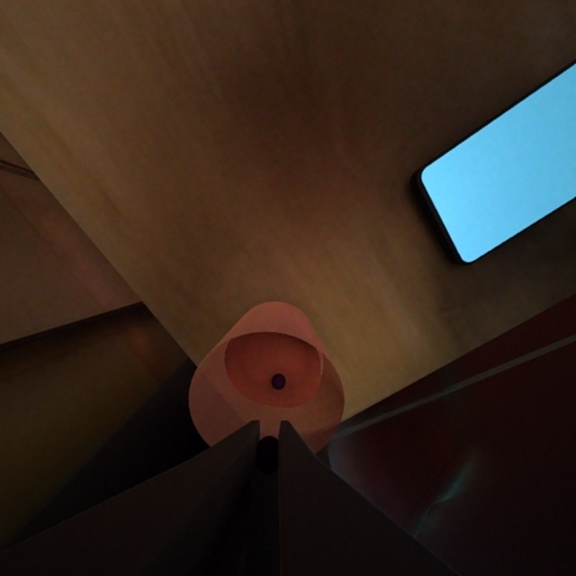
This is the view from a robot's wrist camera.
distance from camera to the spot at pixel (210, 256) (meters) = 0.129
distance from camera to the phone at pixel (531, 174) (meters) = 0.113
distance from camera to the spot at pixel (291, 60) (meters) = 0.110
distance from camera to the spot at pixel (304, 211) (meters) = 0.124
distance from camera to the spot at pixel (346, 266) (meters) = 0.131
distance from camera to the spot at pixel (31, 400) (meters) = 0.267
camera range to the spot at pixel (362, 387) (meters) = 0.148
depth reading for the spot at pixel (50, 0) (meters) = 0.104
